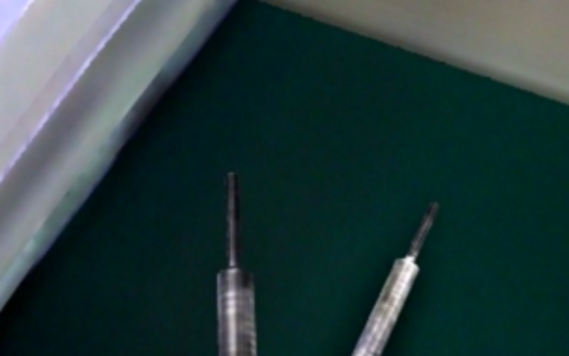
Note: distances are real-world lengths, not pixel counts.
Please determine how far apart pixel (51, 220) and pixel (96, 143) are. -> 25 mm.
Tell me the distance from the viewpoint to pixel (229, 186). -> 116 mm.
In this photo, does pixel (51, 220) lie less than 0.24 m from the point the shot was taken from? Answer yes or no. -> Yes.
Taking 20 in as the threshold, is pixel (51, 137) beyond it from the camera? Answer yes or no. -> No.
